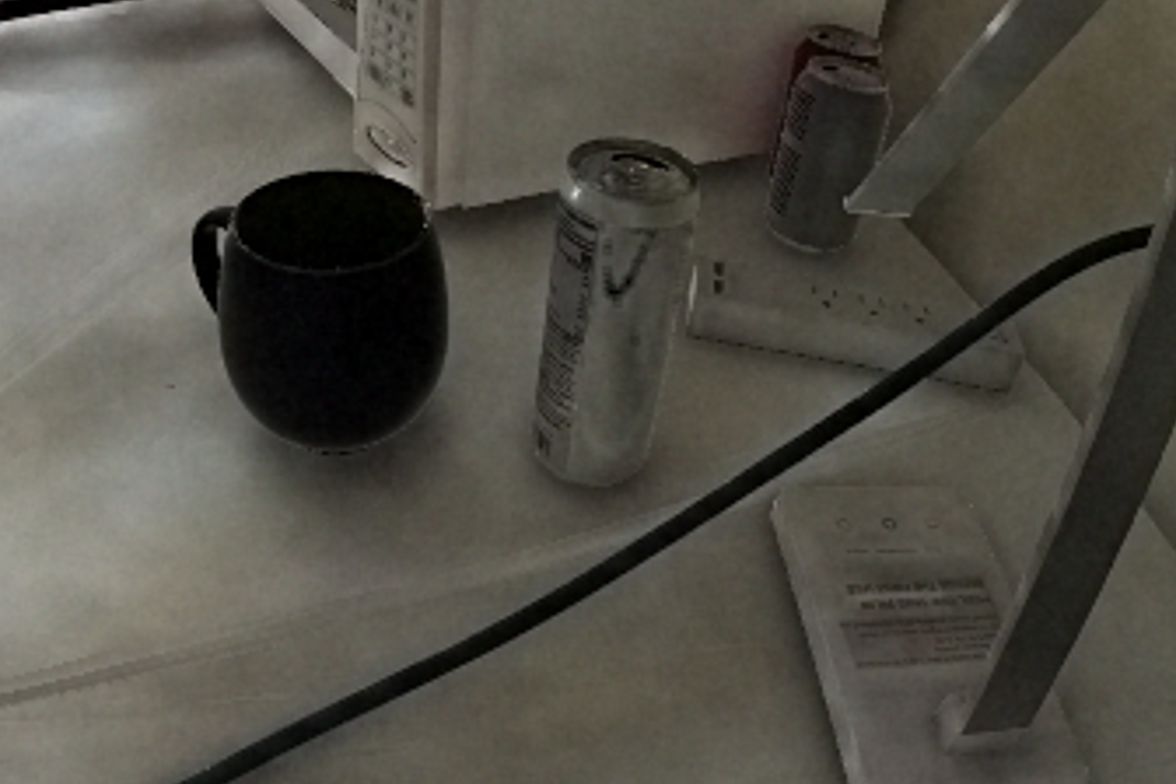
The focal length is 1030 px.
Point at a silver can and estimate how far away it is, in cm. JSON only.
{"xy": [631, 194], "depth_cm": 39.3}
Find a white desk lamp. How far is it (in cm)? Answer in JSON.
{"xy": [957, 631], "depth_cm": 41.2}
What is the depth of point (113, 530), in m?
0.430
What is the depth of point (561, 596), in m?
0.370
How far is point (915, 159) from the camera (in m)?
0.429
